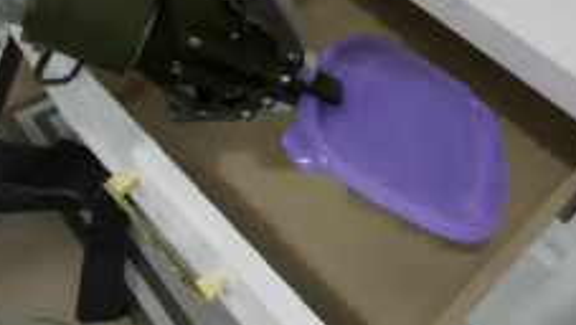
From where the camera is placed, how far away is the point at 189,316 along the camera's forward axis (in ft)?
4.02

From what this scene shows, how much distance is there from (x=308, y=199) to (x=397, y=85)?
0.634 ft

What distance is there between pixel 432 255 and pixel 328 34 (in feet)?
1.11

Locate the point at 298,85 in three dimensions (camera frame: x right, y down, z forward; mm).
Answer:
(10, -49, 332)

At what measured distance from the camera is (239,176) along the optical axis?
0.57 meters

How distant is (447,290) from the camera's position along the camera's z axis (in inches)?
18.96

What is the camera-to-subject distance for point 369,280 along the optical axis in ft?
1.62

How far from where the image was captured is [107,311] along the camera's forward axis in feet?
3.68

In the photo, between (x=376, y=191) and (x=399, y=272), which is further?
(x=399, y=272)

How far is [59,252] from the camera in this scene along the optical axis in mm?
1347

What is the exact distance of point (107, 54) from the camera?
0.29m

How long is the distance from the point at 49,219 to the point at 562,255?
4.023 ft

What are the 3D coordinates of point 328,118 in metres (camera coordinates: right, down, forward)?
(0.030, -0.030, 0.342)

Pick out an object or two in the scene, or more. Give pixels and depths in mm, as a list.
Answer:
- purple slab (427, 153): 362 mm

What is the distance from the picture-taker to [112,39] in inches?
11.01

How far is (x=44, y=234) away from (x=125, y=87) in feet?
2.86

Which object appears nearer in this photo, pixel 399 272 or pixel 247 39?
pixel 247 39
